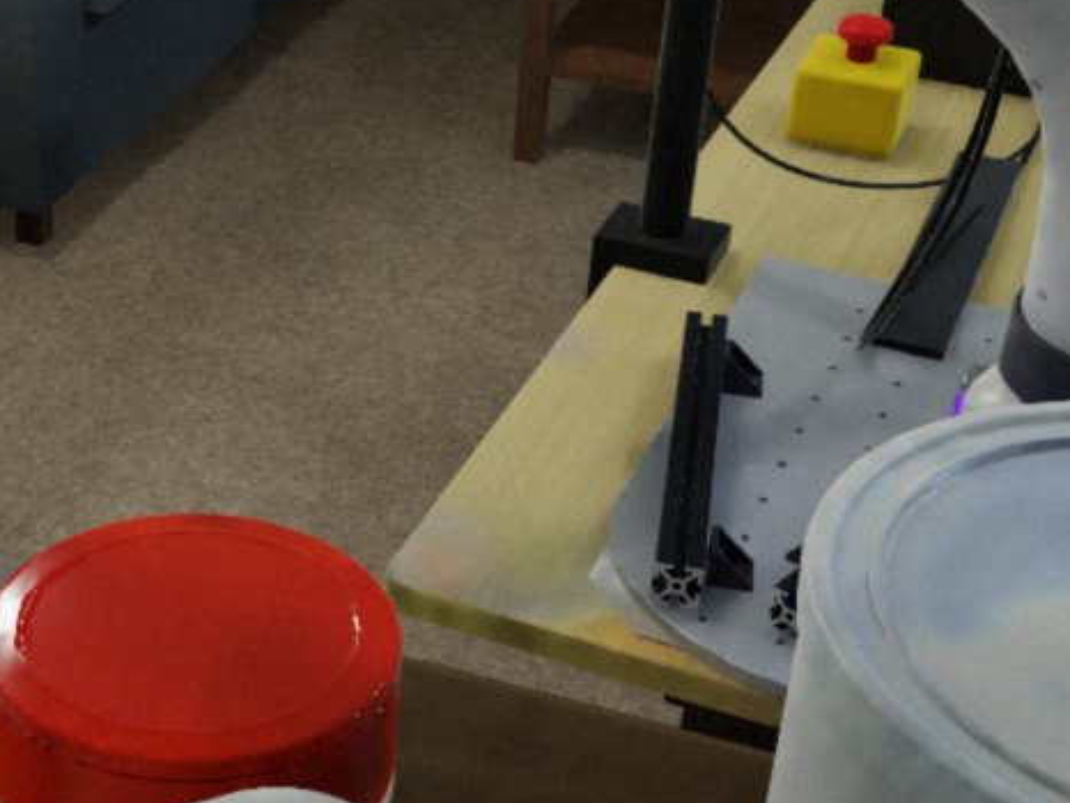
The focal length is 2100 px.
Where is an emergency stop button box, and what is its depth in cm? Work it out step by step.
Location: (869, 99)
Edges: (841, 151), (868, 14)
Apparent size = √((868 − 841)² + (151 − 14)²) = 140 px
Real size ≈ 10.2 cm
Depth = focal length × real size / apparent size = 2100 × 10.2 / 140 = 153.0 cm
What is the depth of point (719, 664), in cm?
104.8
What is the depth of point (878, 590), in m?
0.251
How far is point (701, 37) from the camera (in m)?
1.328
